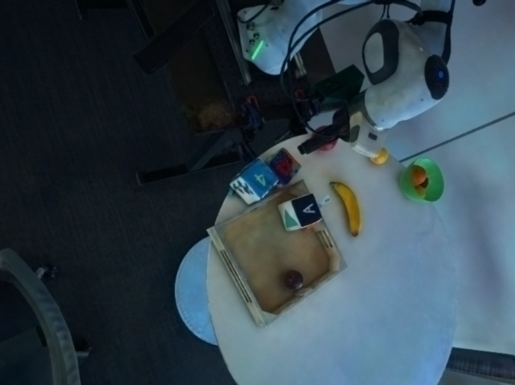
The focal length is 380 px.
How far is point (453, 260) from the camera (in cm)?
137.4
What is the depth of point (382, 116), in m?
0.703
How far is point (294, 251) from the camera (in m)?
1.070
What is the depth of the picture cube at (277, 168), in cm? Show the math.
Actual span ≈ 8.5 cm
Edges: (268, 158), (289, 181)
Span in pixels = sqrt((289 - 268)^2 + (181 - 158)^2) = 31 px
Depth = focal length * actual span / span in pixels = 380 * 8.5 / 31 = 104.2 cm
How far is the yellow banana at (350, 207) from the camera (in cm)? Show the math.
Actual span ≈ 15.8 cm
Edges: (339, 182), (360, 229)
Span in pixels = sqrt((360 - 339)^2 + (229 - 182)^2) = 51 px
Depth = focal length * actual span / span in pixels = 380 * 15.8 / 51 = 117.7 cm
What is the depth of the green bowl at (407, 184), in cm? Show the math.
Actual span ≈ 15.5 cm
Edges: (421, 157), (421, 202)
Span in pixels = 202 - 157 = 45 px
Depth = focal length * actual span / span in pixels = 380 * 15.5 / 45 = 130.9 cm
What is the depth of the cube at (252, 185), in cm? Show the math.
Actual span ≈ 9.0 cm
Edges: (239, 172), (263, 195)
Span in pixels = sqrt((263 - 239)^2 + (195 - 172)^2) = 33 px
Depth = focal length * actual span / span in pixels = 380 * 9.0 / 33 = 103.6 cm
